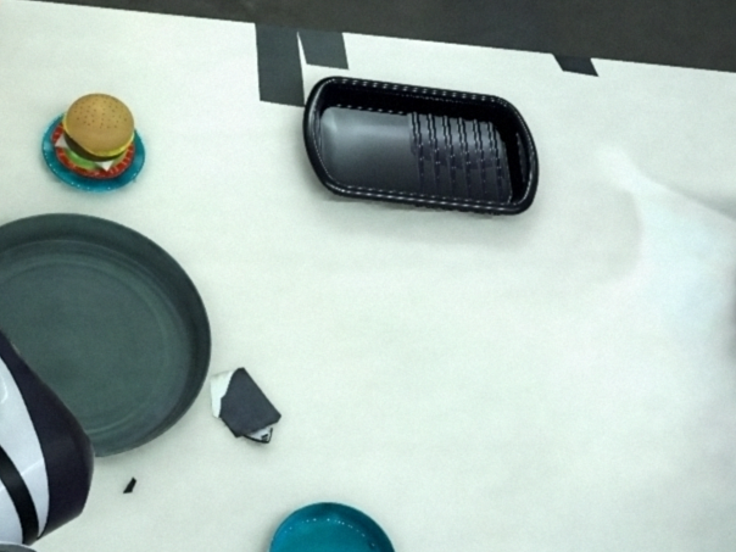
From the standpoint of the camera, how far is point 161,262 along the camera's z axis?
5.309 ft

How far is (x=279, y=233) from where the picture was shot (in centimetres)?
170.9

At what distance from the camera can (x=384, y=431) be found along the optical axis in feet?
5.33

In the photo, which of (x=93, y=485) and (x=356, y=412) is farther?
(x=356, y=412)

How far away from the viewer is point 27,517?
3.543 feet

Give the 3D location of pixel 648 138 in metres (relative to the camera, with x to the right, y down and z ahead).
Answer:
(0.308, -0.151, 1.916)

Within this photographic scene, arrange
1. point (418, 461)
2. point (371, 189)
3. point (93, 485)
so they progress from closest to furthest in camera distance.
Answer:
point (93, 485) → point (418, 461) → point (371, 189)

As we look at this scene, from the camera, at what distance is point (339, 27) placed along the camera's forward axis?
2.90m

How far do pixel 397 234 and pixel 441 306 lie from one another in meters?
0.09

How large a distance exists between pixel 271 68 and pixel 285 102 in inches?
1.79

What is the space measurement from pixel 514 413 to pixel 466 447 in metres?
0.07

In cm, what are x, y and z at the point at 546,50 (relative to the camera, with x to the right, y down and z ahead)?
(30.8, -38.9, 299.8)

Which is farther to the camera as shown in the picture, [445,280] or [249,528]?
[445,280]

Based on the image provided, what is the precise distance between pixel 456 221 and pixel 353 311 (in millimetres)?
166

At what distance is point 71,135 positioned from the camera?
5.370 feet

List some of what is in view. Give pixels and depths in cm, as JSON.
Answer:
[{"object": "black baking tray", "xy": [391, 133], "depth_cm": 181.3}]

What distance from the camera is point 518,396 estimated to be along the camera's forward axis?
168.8 cm

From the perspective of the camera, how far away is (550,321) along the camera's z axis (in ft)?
5.73
